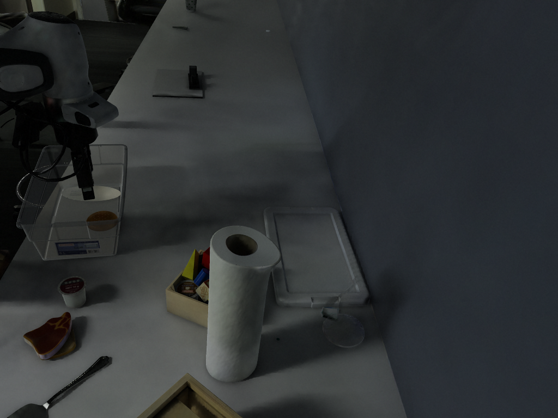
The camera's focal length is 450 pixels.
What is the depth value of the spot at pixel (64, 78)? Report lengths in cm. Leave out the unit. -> 77.2
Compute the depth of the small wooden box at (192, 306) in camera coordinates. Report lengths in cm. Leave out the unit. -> 84.3
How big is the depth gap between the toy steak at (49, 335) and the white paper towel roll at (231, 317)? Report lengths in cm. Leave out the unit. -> 11.8
